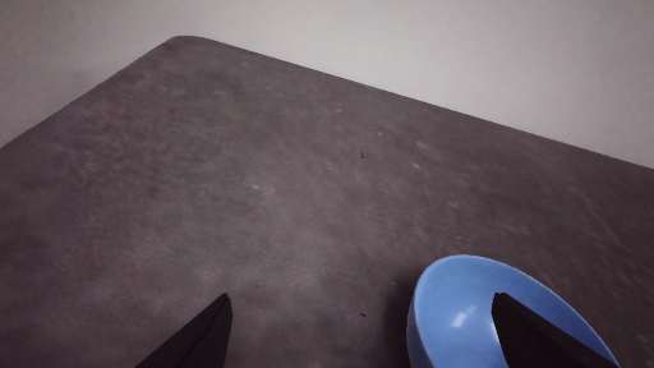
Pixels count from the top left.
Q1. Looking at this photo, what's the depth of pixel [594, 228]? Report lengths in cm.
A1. 49.0

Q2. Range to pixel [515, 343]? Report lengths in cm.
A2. 10.8

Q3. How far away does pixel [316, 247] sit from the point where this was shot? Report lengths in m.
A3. 0.322

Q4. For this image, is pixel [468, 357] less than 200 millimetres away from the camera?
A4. no

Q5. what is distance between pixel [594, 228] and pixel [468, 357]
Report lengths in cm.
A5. 34.0

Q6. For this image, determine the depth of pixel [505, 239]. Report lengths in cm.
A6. 41.1

